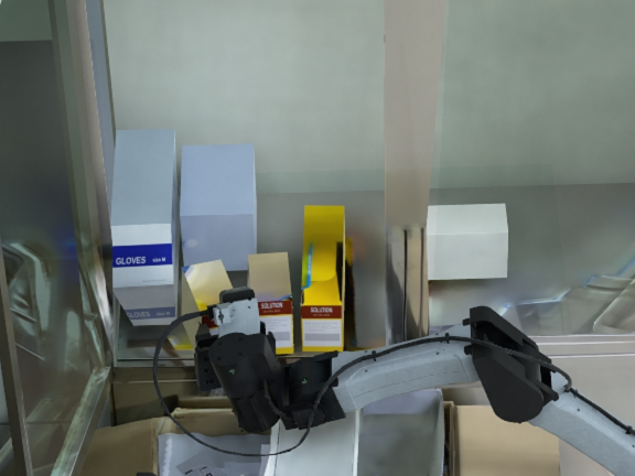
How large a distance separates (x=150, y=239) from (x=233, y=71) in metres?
0.30

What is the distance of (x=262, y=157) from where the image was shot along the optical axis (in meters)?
3.82

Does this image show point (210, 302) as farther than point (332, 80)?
No

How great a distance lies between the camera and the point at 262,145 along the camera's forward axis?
3.81 m

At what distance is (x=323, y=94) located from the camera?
3750mm

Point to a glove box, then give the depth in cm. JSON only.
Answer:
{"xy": [153, 258], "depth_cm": 358.5}

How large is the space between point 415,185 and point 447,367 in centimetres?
23.4

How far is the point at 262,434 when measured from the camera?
360.1cm

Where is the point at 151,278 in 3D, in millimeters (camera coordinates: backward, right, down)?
(-3602, -222, 54)

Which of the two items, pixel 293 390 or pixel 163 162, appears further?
pixel 163 162

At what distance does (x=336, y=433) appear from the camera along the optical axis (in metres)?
3.45

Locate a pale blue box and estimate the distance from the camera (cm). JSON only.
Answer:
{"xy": [225, 205], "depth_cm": 362.6}

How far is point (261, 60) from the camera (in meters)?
3.71

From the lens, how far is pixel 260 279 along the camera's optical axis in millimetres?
3530

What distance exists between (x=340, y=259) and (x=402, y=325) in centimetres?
13.9

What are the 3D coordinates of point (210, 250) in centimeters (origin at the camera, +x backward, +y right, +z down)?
(-365.6, -14.6, 1.7)

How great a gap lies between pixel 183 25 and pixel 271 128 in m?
0.22

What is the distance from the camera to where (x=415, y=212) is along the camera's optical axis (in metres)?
3.35

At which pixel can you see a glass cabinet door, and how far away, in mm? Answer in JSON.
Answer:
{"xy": [36, 117], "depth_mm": 3048}
